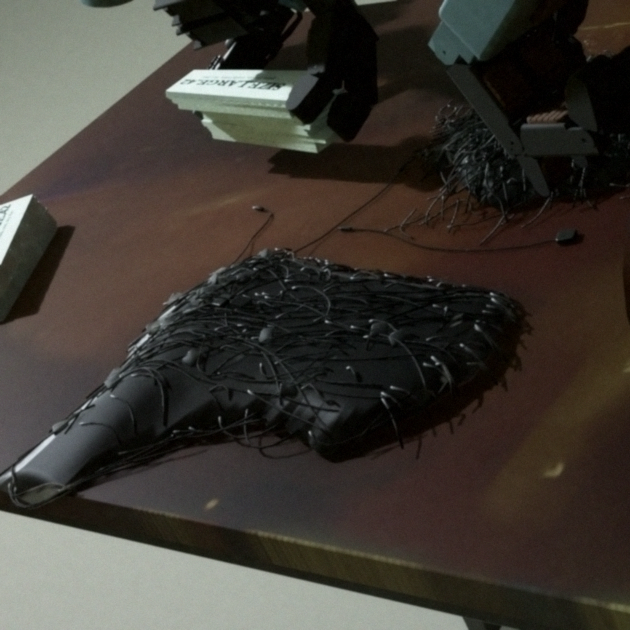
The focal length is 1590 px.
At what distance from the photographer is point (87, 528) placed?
91.1 centimetres

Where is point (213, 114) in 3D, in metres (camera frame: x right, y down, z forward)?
(-0.069, -0.137, 1.083)

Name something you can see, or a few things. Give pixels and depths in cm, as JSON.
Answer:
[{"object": "thin black cord", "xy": [342, 227], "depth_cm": 97.1}]

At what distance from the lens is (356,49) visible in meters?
1.01

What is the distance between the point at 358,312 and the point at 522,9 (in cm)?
23.1

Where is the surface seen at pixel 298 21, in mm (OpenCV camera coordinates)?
(-12, -209, 1130)

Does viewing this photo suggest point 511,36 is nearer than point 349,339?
Yes

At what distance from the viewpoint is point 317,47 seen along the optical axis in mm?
995

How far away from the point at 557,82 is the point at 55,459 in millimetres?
344

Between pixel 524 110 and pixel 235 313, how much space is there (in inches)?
9.82

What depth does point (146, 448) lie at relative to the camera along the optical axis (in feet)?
2.77

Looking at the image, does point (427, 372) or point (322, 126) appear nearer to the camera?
point (427, 372)

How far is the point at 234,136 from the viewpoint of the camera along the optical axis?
108.3cm

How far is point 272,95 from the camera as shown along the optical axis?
101.5 cm

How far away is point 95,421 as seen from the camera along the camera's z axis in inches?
34.50

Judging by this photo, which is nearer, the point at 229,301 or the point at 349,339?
the point at 349,339

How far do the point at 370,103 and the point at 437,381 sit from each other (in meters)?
0.30

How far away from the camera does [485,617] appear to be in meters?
0.71
